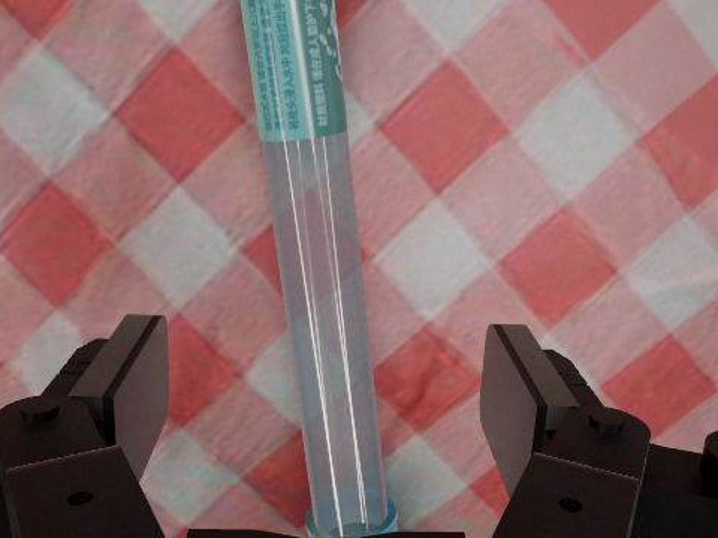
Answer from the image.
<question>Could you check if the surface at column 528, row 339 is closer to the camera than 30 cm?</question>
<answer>yes</answer>
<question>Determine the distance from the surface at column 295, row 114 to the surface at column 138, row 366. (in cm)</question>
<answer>~11.4 cm</answer>
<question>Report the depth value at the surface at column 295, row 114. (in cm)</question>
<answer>Depth: 22.5 cm.</answer>
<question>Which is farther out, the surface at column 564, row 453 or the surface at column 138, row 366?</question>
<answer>The surface at column 138, row 366, I'd say.</answer>
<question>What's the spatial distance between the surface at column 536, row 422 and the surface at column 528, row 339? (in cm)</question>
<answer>Just about 2.6 cm.</answer>
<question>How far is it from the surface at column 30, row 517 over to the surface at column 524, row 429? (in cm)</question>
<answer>The distance is about 7.5 cm.</answer>
